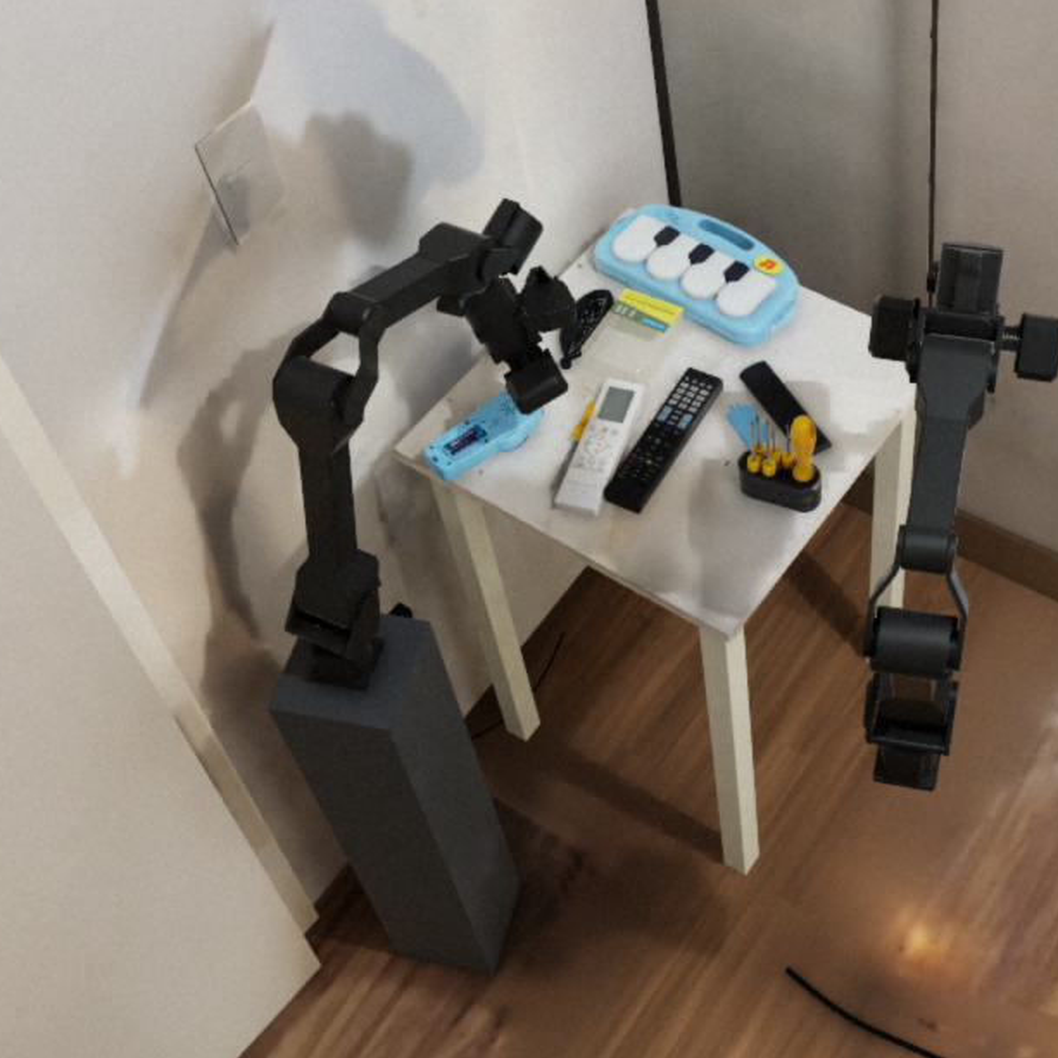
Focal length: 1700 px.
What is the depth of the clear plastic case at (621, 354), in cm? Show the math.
Real span ≈ 13.6 cm
Edges: (598, 386), (661, 300)
Span in pixels = √((661 - 598)² + (386 - 300)²) = 107 px
Depth = focal length × real span / span in pixels = 1700 × 13.6 / 107 = 216.1 cm
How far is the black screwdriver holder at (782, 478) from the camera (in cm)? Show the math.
Real span ≈ 9.8 cm
Edges: (738, 468), (821, 492)
Span in pixels = √((821 - 738)² + (492 - 468)²) = 86 px
Depth = focal length × real span / span in pixels = 1700 × 9.8 / 86 = 193.7 cm
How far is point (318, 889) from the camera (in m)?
2.487
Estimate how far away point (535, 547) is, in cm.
262.4
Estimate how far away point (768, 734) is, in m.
2.611
